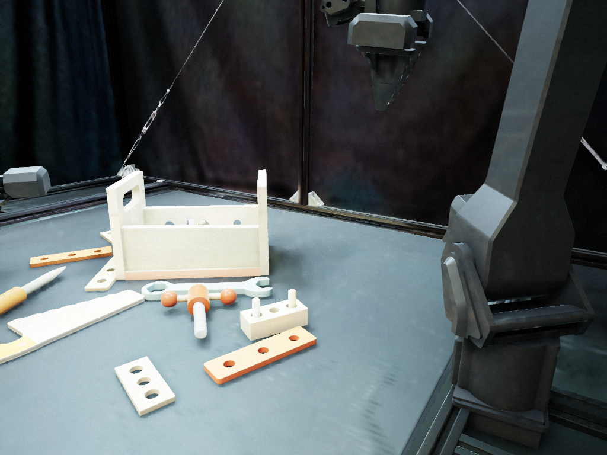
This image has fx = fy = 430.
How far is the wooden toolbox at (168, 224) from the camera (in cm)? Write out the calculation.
True span ≈ 20.4 cm
Edge pixels: (110, 226), (267, 221)
Apparent span = √((267 - 110)² + (226 - 221)²) = 157 px
Distance from the camera = focal length × true span / apparent span = 430 × 20.4 / 157 = 55.9 cm
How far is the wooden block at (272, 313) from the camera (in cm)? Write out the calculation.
True span ≈ 7.0 cm
Edge pixels: (240, 322), (303, 305)
Apparent span = √((303 - 240)² + (322 - 305)²) = 65 px
Distance from the camera = focal length × true span / apparent span = 430 × 7.0 / 65 = 46.3 cm
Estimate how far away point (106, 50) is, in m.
1.112
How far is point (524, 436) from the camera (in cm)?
30.8
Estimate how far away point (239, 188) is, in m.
1.018
